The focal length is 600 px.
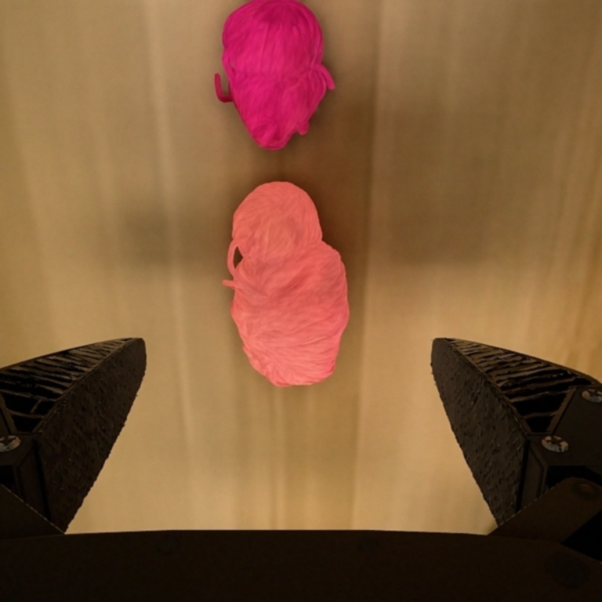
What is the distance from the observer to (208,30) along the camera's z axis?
232 mm

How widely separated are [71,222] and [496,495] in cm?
21.2

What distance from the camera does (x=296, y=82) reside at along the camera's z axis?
0.20 meters

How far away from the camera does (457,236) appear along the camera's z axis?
26.6cm

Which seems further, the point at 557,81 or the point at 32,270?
the point at 32,270

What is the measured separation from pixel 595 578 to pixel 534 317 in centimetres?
23.2

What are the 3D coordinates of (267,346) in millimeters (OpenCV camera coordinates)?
(-14, 18, 245)

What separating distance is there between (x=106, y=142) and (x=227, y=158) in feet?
0.17

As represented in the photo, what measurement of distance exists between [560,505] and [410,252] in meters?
0.18

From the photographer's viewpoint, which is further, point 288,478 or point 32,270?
point 288,478

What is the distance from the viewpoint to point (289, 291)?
23.4cm

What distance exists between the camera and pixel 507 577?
66mm

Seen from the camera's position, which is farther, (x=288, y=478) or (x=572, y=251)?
(x=288, y=478)

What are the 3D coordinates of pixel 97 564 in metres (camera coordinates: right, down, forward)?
(-0.023, 0.030, 0.067)

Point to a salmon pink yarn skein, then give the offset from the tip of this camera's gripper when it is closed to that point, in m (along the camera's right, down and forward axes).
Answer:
(270, 316), offset (-0.008, -0.004, 0.037)

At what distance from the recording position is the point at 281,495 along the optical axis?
33.2 centimetres

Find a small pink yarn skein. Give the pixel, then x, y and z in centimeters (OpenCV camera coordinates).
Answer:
(281,67), at (-0.7, -8.0, 20.4)

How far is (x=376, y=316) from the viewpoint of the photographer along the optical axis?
28.4 centimetres

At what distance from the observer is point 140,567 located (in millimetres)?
67
